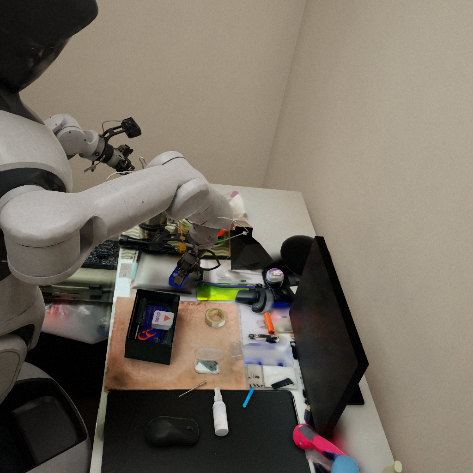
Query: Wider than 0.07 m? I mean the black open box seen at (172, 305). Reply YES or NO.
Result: YES
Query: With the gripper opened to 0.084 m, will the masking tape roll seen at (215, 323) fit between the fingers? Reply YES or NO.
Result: YES
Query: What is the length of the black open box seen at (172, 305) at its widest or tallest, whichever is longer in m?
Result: 0.2
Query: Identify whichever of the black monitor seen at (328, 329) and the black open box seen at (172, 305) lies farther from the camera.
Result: black open box
